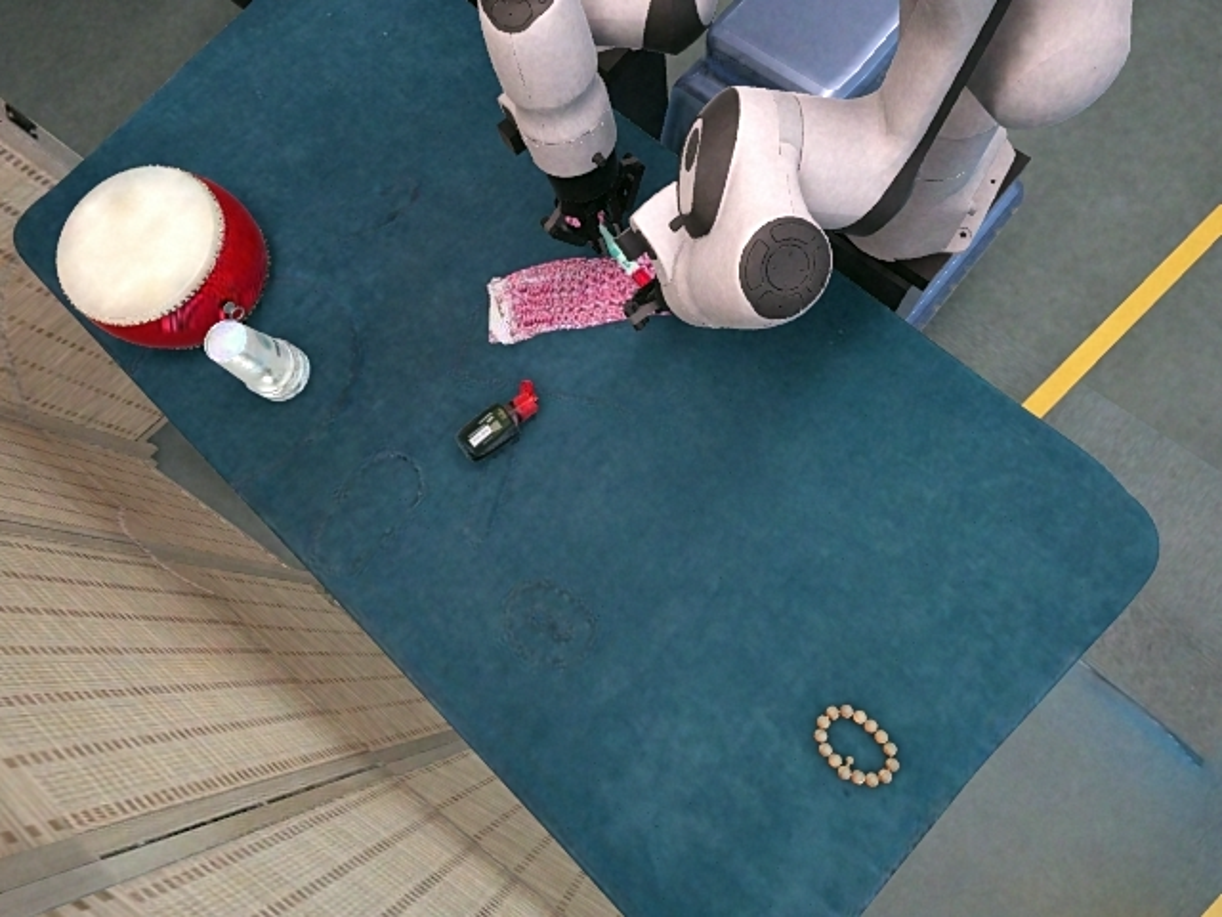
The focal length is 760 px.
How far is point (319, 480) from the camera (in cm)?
94.2
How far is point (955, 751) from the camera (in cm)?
78.7
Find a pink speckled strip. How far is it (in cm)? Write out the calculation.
Pixel: (577, 287)
Opposite edges: (546, 297), (595, 290)
Size in the image = √((595 − 546)² + (297 − 290)²) = 49 px
Physical size ≈ 6.3 cm
Depth = focal length × physical size ÷ size in the image = 760 × 6.3 ÷ 49 = 97.7 cm
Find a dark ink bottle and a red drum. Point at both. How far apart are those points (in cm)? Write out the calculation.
Dark ink bottle: pixel (470, 438), depth ≈ 89.7 cm
Red drum: pixel (153, 235), depth ≈ 92.4 cm
Difference across the image ≈ 46.3 cm
Depth difference = 92.4 − 89.7 = 2.7 cm
Total distance = √(difference across the image² + depth difference²) = √(46.3² + 2.7²) = 46.4 cm
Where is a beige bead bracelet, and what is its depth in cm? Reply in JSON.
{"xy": [890, 763], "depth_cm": 78.0}
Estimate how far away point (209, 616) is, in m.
1.112
